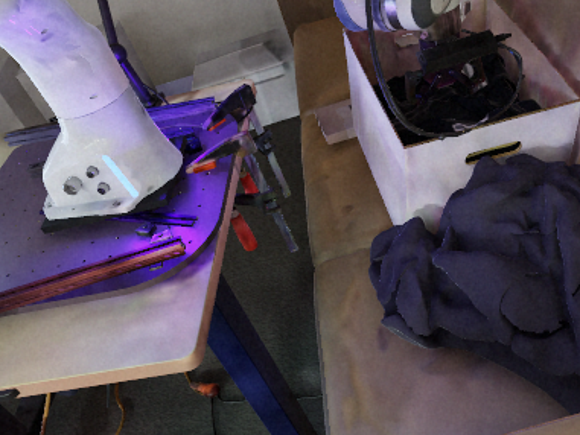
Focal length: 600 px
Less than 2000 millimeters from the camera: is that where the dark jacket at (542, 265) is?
yes
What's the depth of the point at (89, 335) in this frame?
783 millimeters
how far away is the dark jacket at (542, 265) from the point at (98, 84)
672 millimeters
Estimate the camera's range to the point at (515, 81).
1194 millimeters
